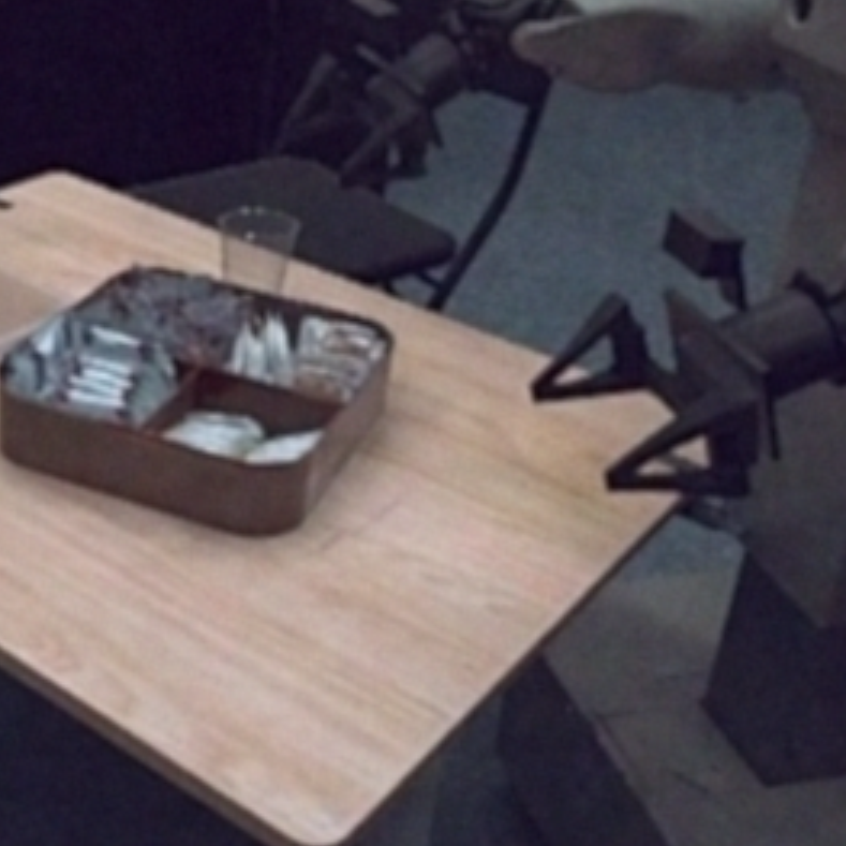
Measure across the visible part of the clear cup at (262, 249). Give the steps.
Actual span: about 6.1 cm
Opposite edges: (222, 240), (289, 255)
Apparent span = sqrt((289 - 222)^2 + (255 - 240)^2) = 69 px
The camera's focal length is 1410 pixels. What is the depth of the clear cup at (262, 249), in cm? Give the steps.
Depth = focal length * actual span / apparent span = 1410 * 6.1 / 69 = 124.7 cm
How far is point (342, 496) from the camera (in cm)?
104.8
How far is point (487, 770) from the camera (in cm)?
165.7
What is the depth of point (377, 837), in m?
0.898
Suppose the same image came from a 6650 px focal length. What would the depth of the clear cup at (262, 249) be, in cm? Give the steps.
Depth = focal length * actual span / apparent span = 6650 * 6.1 / 69 = 587.9 cm
